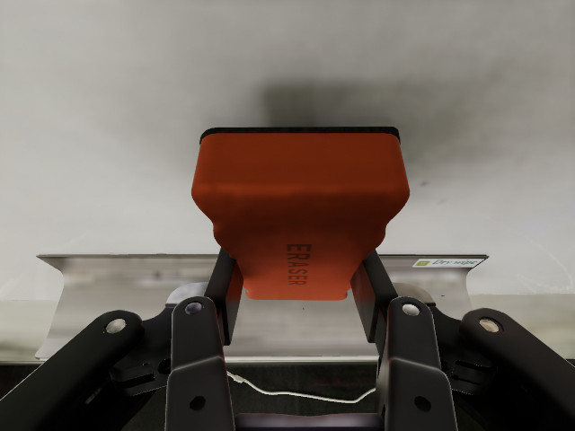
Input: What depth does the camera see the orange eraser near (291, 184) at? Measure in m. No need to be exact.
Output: 0.07m
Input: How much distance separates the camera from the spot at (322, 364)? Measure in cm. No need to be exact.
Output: 102cm
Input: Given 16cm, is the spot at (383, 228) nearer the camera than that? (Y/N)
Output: Y
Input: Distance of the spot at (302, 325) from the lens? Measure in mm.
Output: 214mm
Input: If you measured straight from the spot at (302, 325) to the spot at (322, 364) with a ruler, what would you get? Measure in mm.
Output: 924mm
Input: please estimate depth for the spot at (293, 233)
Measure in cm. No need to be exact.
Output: 9cm
